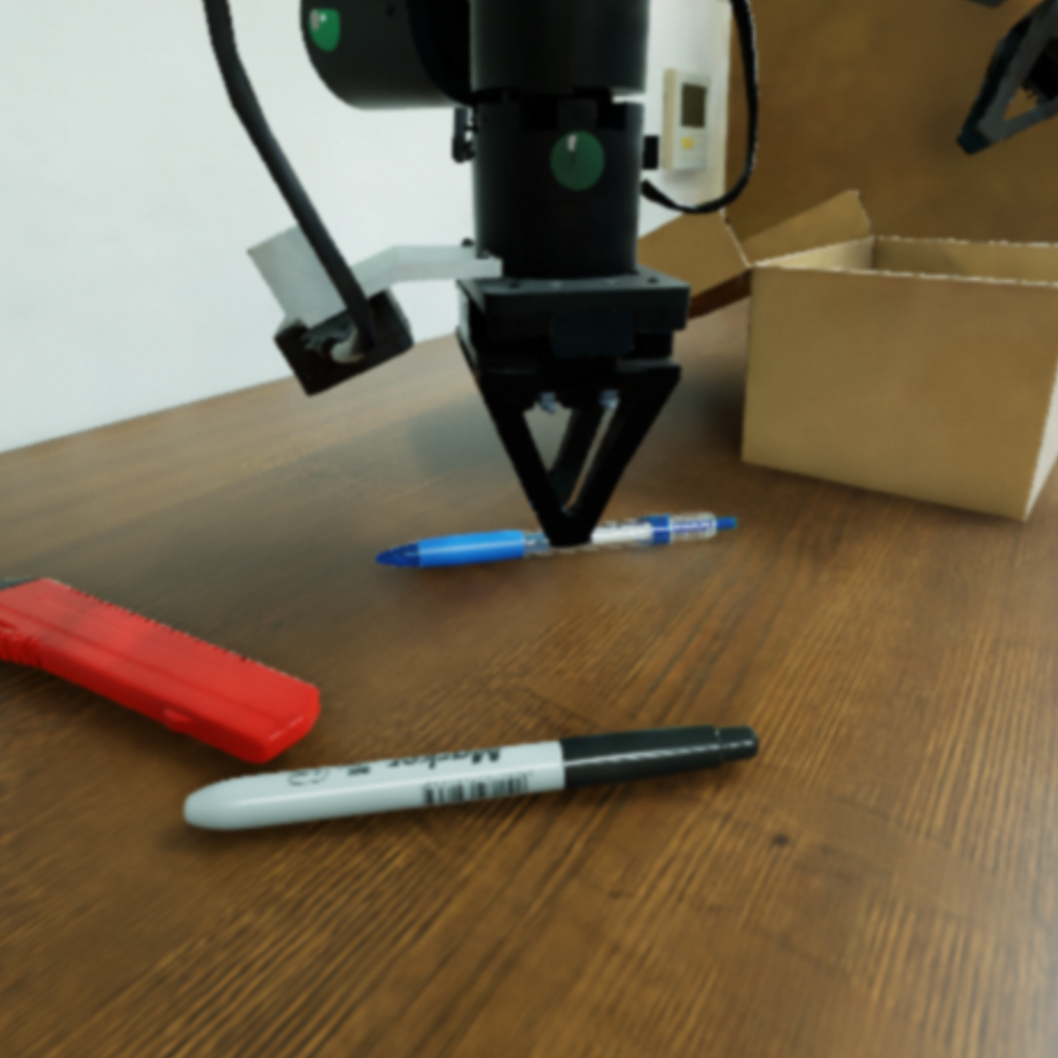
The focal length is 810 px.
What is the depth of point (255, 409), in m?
0.518
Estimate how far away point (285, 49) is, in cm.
55.0
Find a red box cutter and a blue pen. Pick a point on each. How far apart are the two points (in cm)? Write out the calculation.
Red box cutter: at (228, 708), depth ≈ 21.3 cm
Blue pen: at (487, 542), depth ≈ 31.0 cm
Gap in the image plane ≈ 6.9 cm
Depth gap = 31.0 - 21.3 = 9.7 cm
Distance = sqrt(gap in the image plane^2 + depth gap^2) = sqrt(6.9^2 + 9.7^2) = 11.9 cm
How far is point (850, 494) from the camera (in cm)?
37.8
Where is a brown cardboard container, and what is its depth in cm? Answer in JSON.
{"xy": [930, 368], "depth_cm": 35.0}
